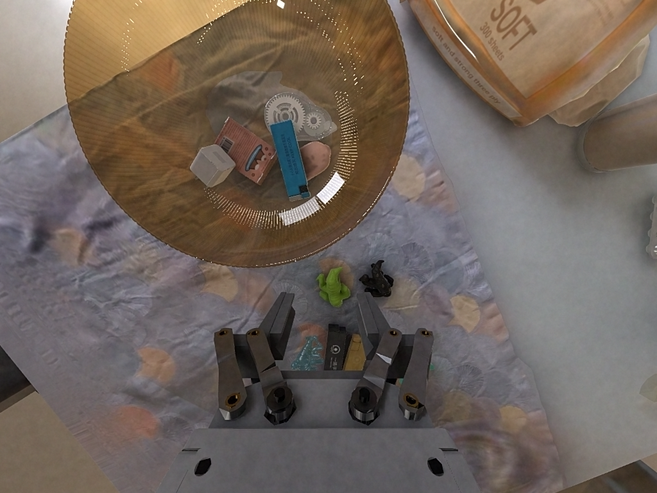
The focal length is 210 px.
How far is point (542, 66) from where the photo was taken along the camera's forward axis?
208 mm

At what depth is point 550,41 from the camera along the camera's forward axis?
0.197 metres

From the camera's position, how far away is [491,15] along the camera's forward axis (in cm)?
19.7

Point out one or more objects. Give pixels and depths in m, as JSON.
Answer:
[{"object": "blue lighter", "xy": [298, 192], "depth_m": 0.228}, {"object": "black rectangular box", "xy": [335, 348], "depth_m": 0.276}, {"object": "black dinosaur toy", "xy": [380, 290], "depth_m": 0.253}, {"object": "small pink box", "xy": [261, 156], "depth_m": 0.225}, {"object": "pink rounded oblong block", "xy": [312, 150], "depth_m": 0.230}, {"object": "light blue animal toy", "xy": [307, 363], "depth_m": 0.263}]

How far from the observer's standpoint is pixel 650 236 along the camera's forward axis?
269mm

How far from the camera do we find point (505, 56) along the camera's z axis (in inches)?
8.34

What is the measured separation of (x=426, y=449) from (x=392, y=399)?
0.082 feet

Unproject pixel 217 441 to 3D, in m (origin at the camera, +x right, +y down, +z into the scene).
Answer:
(-0.036, 0.064, 0.069)

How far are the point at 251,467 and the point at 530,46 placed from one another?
1.205 ft

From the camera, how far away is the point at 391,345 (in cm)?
11.7

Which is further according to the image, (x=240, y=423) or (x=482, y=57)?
(x=482, y=57)

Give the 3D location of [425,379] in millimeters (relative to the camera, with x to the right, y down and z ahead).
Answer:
(44, 61, 96)

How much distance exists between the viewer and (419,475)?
0.061 metres

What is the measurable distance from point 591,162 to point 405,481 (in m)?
0.384

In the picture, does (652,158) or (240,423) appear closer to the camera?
(240,423)

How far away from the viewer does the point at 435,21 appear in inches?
8.45

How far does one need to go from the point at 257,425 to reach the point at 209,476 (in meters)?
0.022

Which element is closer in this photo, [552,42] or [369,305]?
[369,305]
